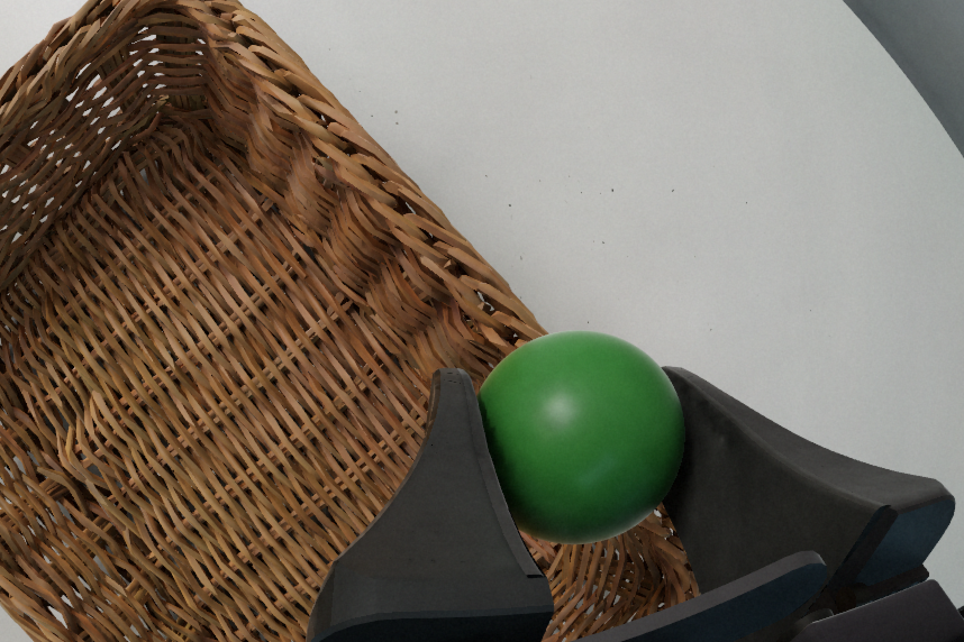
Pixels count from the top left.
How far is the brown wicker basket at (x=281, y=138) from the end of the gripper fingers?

About 12.0 centimeters.

